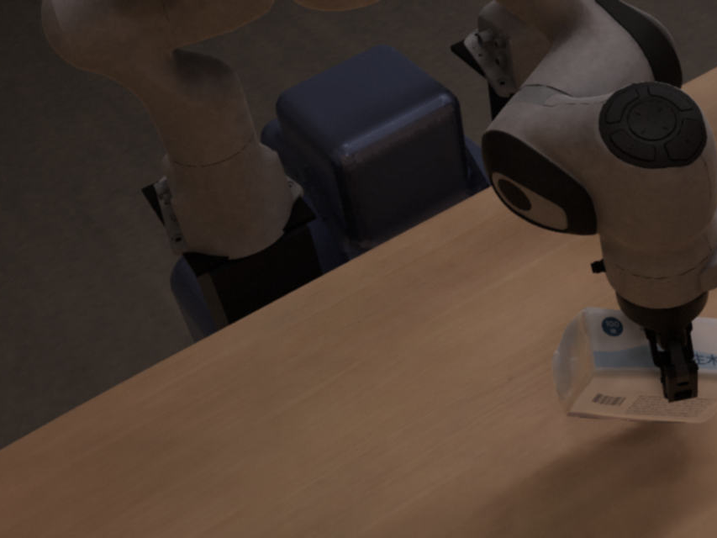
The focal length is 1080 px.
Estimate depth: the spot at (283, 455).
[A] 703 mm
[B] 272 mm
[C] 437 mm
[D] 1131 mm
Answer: D
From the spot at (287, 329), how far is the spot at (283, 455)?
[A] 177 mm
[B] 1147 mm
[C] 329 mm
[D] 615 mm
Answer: A
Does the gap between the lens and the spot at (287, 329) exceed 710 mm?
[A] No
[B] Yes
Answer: B
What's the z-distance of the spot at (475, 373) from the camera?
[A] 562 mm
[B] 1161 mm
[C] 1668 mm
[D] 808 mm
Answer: B
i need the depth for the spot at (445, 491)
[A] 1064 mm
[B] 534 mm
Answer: A
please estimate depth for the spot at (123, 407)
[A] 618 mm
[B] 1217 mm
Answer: B
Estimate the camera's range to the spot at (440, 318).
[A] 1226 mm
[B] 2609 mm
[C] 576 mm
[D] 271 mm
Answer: A
